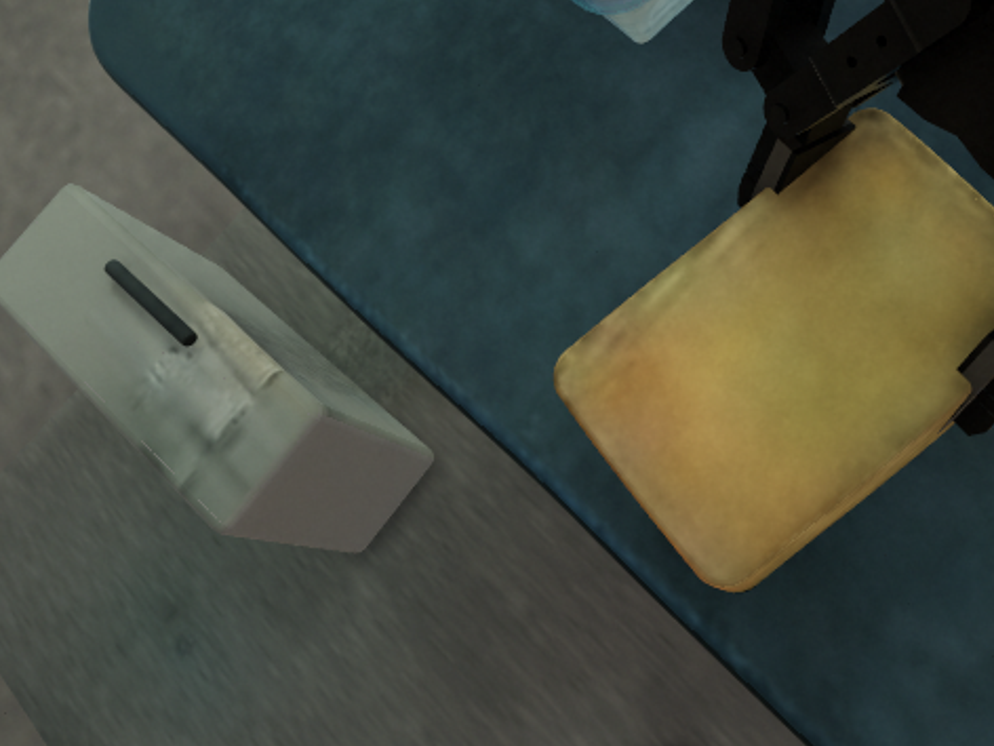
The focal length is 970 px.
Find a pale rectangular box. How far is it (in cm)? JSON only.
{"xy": [169, 374], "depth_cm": 89.6}
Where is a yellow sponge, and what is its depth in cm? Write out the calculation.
Pixel: (799, 405)
Opposite edges: (631, 493), (987, 200)
Apparent size = √((987 - 631)² + (493 - 200)²) = 461 px
True size ≈ 10.8 cm
Depth = focal length · true size / apparent size = 970 · 10.8 / 461 = 22.7 cm
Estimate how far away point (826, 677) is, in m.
0.285
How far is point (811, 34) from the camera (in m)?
0.232
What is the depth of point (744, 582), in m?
0.218
